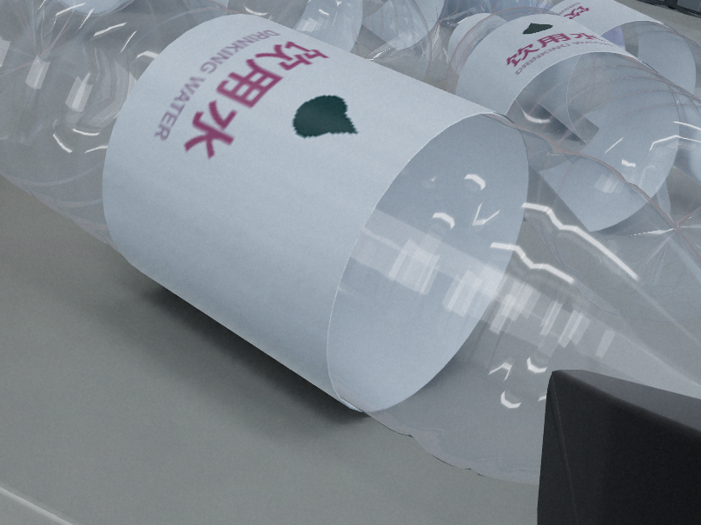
From where the picture was taken, the surface at 205,353 is about 18 cm away.
From the surface at 136,317 to the surface at 437,522 it is 8 cm.
A string stretched from the clear water bottle at 243,186 to the surface at 73,388 would measure 5 cm.
The estimated depth of the clear water bottle at 243,186 from the camera is 16 cm.
The camera is separated from the surface at 73,388 by 16 cm.
